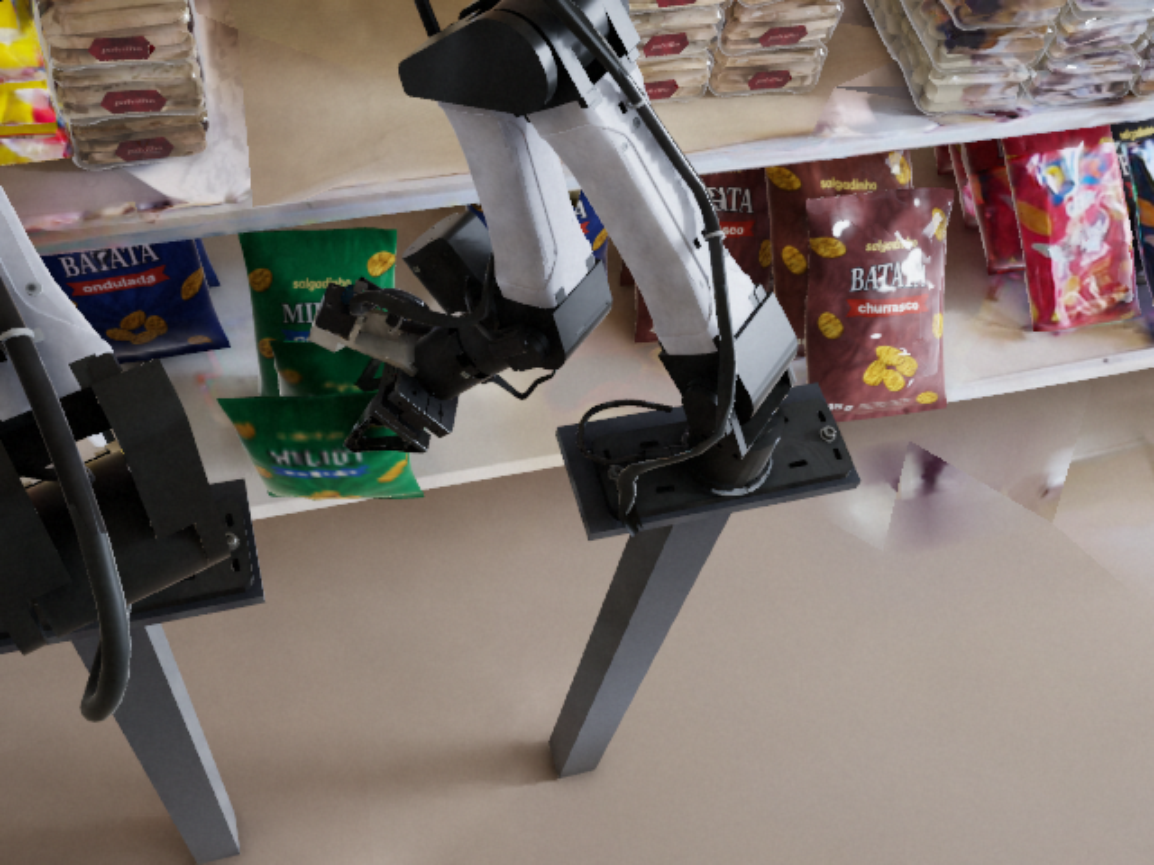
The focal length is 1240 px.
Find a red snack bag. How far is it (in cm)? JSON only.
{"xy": [1093, 285], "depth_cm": 152.2}
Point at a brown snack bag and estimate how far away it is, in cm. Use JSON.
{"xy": [879, 260], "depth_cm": 136.3}
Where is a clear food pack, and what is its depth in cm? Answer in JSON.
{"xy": [983, 44], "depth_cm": 112.6}
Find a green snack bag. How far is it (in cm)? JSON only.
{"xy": [311, 444], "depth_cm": 108.6}
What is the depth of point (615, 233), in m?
0.809
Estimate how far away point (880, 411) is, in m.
1.476
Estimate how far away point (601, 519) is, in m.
0.921
